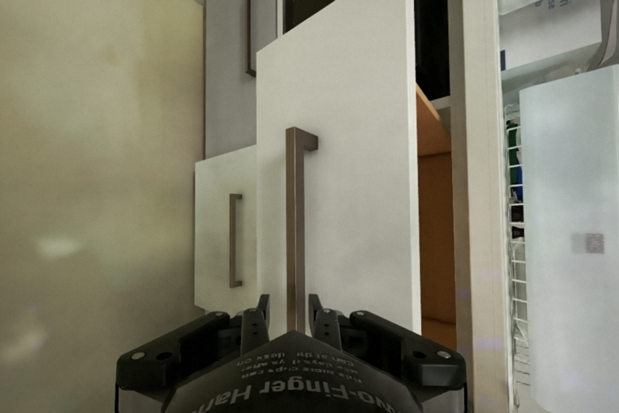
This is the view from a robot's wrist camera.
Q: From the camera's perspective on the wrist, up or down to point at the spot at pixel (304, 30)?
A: Move up in the image.
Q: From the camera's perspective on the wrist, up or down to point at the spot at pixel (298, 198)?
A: Move up in the image.
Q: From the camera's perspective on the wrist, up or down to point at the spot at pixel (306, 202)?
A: Move up in the image.
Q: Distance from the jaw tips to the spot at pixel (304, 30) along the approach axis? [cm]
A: 3.5 cm in the pointing direction.
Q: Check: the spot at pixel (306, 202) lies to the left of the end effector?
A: Nope.
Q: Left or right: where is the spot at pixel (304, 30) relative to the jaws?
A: The answer is right.
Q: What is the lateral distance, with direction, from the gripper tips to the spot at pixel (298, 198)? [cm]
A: Should be 0.8 cm to the right.
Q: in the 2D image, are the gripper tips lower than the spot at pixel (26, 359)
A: Nope.
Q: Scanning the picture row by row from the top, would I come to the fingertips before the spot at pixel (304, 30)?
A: Nope.
